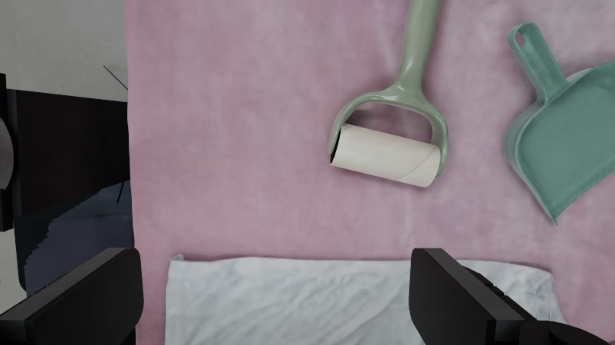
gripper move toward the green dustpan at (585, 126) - right by 310 mm, up by 43 mm, forward by 260 mm
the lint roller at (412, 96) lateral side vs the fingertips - right
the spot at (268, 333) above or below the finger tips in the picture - below
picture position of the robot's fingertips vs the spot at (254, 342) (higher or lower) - higher
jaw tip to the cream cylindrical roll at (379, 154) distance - 235 mm
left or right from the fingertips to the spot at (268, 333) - left
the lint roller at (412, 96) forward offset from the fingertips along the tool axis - 221 mm
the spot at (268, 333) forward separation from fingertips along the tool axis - 264 mm
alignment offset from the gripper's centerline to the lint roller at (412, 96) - right by 112 mm, up by 70 mm
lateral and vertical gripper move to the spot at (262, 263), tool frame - left by 34 mm, down by 110 mm
